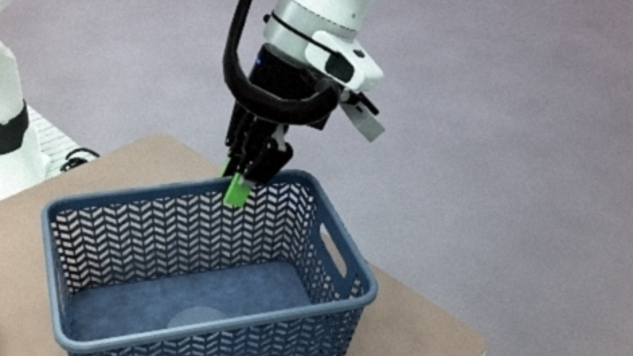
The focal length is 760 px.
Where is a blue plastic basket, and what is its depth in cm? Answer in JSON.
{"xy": [260, 324], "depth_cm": 69.3}
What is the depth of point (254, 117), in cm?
81.4
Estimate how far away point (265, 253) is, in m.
0.960
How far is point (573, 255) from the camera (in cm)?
239.4
